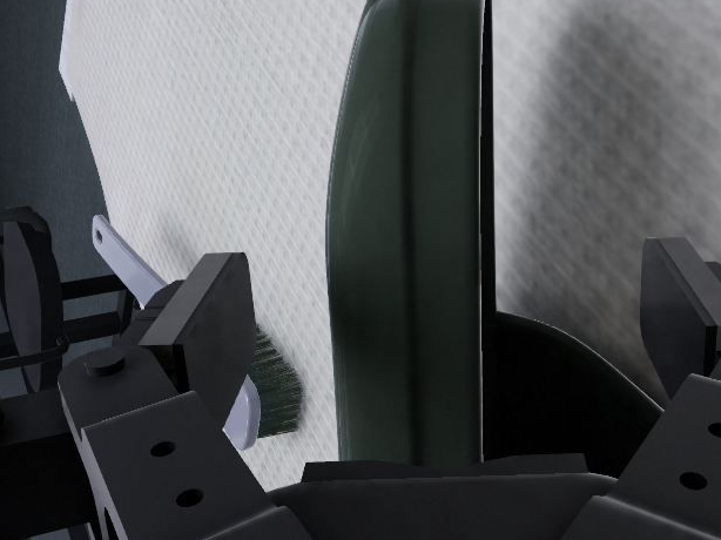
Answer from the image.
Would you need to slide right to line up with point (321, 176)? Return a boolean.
False
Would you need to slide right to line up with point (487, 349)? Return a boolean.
True
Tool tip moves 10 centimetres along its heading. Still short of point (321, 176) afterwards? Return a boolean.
True
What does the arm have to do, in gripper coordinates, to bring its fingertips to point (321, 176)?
5.7 centimetres to the left, 4.5 centimetres down, 21.1 centimetres forward
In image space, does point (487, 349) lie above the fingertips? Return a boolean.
False
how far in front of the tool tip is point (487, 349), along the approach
Around 8.2 centimetres
